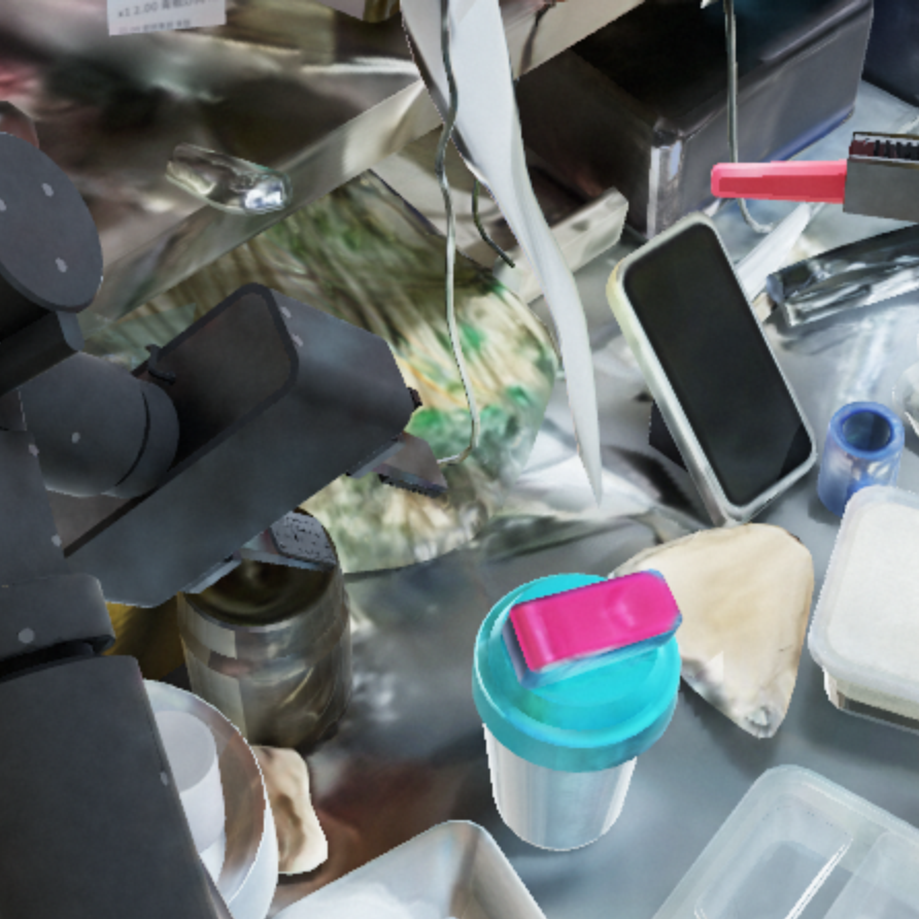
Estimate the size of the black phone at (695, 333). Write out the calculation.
Actual size: about 15.6 cm
Endpoints: (651, 241), (774, 500)
Size in the image = sqrt((774 - 651)^2 + (500 - 241)^2) = 287 px
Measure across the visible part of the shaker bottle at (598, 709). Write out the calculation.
Actual size: about 8.7 cm
Endpoints: (478, 709), (673, 709)
Size in the image = 673 - 478 = 195 px
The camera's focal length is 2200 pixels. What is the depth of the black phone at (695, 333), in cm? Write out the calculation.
Depth = focal length * actual size / size in the image = 2200 * 15.6 / 287 = 119.6 cm
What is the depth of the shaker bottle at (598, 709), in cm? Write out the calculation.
Depth = focal length * actual size / size in the image = 2200 * 8.7 / 195 = 98.2 cm
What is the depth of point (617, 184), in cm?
131.2
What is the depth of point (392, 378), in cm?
80.0
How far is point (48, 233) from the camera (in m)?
0.619
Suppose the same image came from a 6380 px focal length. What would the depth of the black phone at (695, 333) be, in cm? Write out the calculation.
Depth = focal length * actual size / size in the image = 6380 * 15.6 / 287 = 346.8 cm
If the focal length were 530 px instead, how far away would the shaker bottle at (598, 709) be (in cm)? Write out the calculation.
Depth = focal length * actual size / size in the image = 530 * 8.7 / 195 = 23.6 cm
